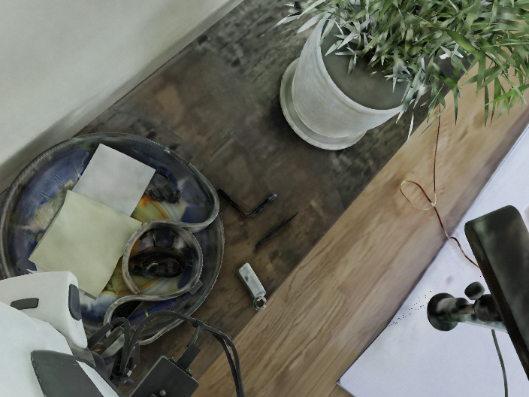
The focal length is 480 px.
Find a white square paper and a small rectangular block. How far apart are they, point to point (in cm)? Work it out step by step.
White square paper: at (104, 183), depth ≈ 65.2 cm
Small rectangular block: at (251, 281), depth ≈ 70.8 cm
Gap in the image plane ≈ 23.6 cm
Depth gap = 70.8 - 65.2 = 5.6 cm
Distance = √(gap in the image plane² + depth gap²) = √(23.6² + 5.6²) = 24.3 cm
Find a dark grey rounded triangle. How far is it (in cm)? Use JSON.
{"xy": [167, 192], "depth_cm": 68.4}
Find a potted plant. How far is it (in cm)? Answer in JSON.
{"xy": [378, 75], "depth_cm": 67.3}
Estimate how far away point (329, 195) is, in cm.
79.7
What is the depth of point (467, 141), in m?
1.908
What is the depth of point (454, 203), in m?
1.841
